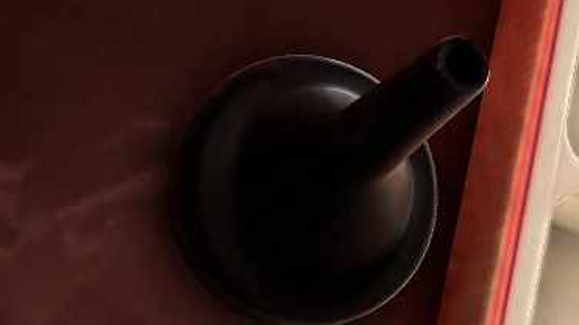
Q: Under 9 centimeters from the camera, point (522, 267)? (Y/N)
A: N.
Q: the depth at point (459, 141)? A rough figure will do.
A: 20 centimeters.
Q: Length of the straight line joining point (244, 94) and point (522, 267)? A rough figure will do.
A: 5 centimeters.
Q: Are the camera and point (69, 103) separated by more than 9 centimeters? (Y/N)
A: Y.
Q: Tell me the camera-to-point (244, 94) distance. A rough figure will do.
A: 18 centimeters.
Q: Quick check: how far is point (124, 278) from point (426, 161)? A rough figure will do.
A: 5 centimeters.
